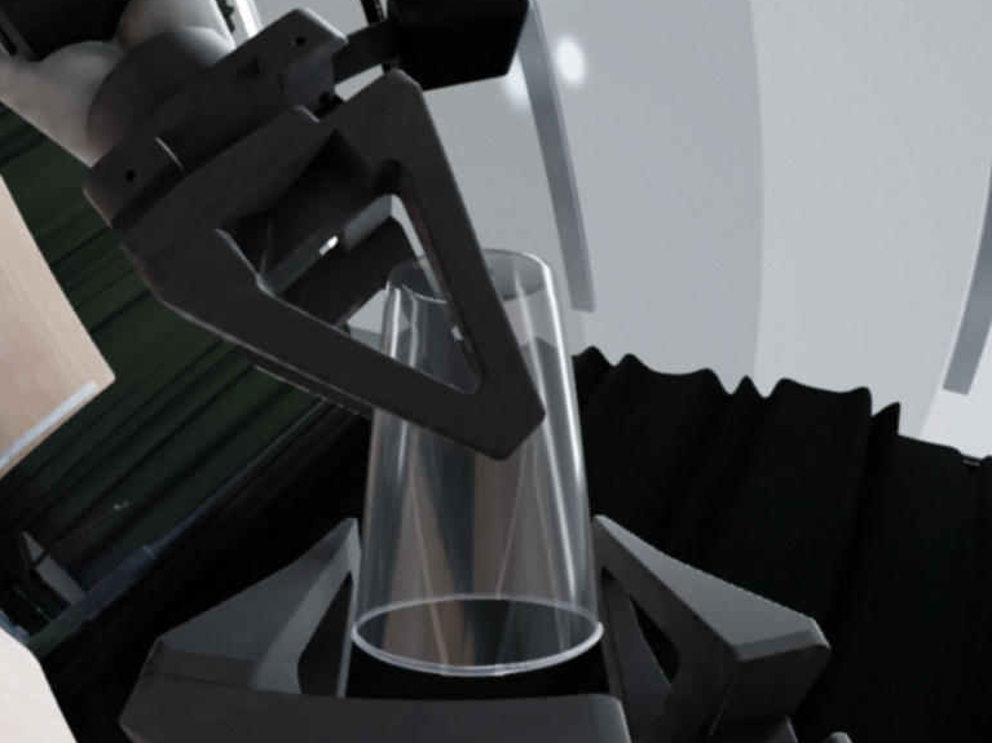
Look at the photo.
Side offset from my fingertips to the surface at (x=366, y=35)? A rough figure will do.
3 cm to the left
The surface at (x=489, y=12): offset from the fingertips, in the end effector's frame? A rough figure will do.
1 cm to the right, 14 cm up, 6 cm forward
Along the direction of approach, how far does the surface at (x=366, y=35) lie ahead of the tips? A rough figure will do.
6 cm
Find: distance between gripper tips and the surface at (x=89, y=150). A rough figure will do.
16 cm
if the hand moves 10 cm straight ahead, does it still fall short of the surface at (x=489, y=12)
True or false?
false
